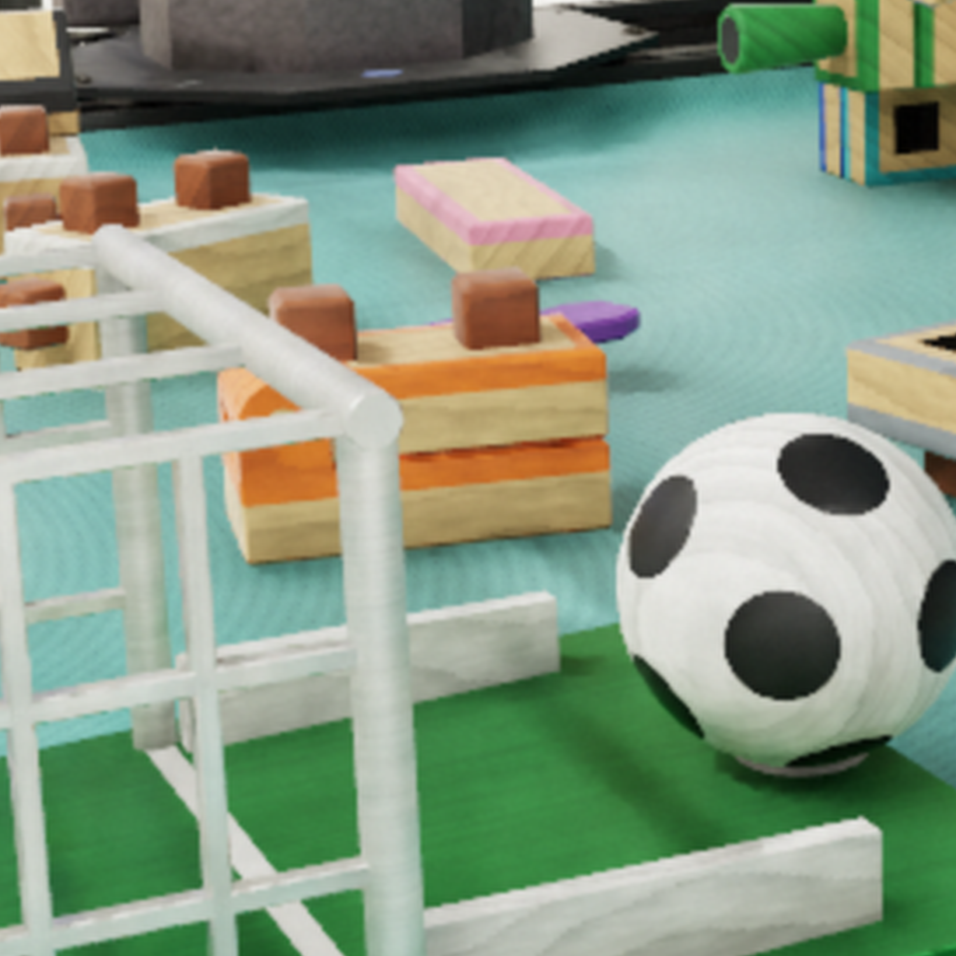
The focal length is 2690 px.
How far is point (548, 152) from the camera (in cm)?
85.5
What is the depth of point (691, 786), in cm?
33.3
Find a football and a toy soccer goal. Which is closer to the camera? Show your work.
Football: pixel (849, 621), depth ~ 31.5 cm
Toy soccer goal: pixel (593, 908), depth ~ 28.1 cm
Comparison: 28.1 < 31.5
Answer: toy soccer goal
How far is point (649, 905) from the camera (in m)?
0.283
